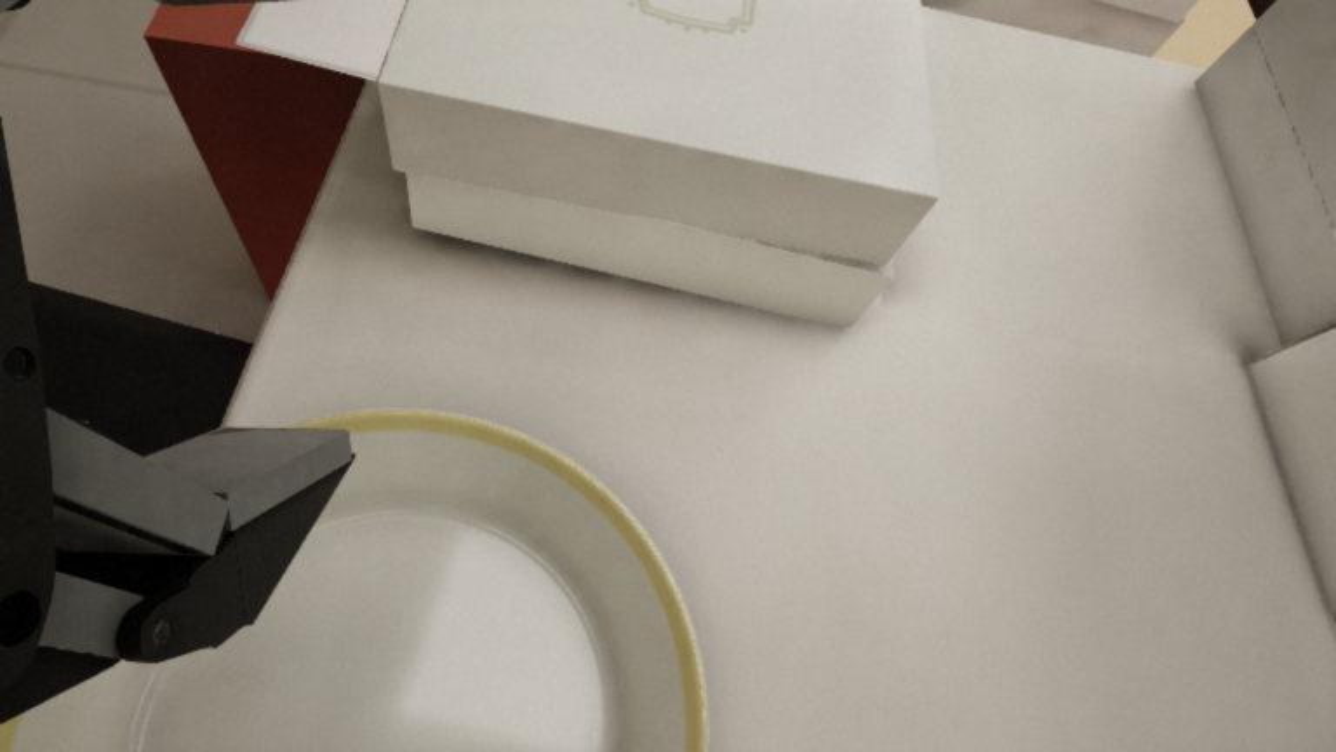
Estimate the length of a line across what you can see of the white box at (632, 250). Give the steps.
True size ≈ 19.5 cm
Edge pixels: (410, 212), (881, 293)
Apparent size = √((881 - 410)² + (293 - 212)²) = 478 px
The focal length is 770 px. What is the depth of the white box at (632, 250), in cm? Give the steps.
Distance = focal length · true size / apparent size = 770 · 19.5 / 478 = 31.4 cm
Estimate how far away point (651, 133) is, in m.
0.260
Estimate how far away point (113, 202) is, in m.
1.127
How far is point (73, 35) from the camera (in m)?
1.244
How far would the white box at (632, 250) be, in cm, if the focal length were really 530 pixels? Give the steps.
Distance = focal length · true size / apparent size = 530 · 19.5 / 478 = 21.6 cm
